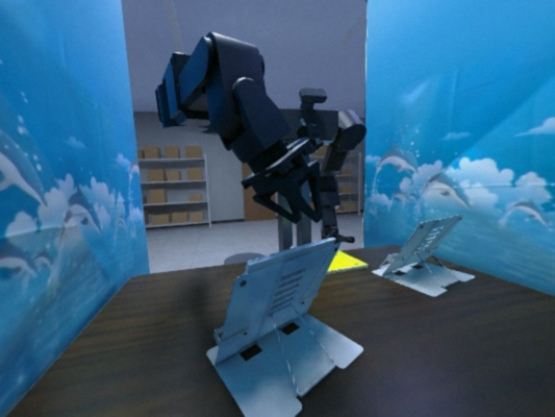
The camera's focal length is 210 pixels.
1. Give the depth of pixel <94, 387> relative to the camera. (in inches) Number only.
11.0
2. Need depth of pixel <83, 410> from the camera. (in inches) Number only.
9.8
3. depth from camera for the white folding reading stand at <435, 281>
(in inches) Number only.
23.2
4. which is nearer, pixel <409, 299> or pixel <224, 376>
pixel <224, 376>
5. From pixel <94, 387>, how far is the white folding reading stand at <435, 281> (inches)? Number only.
29.1
